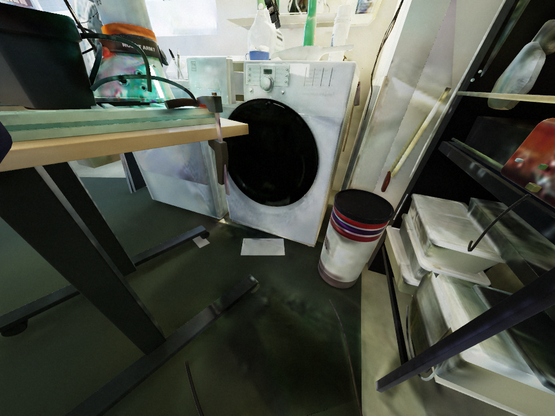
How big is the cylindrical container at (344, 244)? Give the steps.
Real span ~ 55.5 cm
Edges: (323, 278), (371, 192)
Span in pixels = sqrt((371 - 323)**2 + (278 - 192)**2) = 98 px
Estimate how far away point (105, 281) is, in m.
0.45
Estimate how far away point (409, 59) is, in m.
0.62
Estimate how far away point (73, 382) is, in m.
0.67
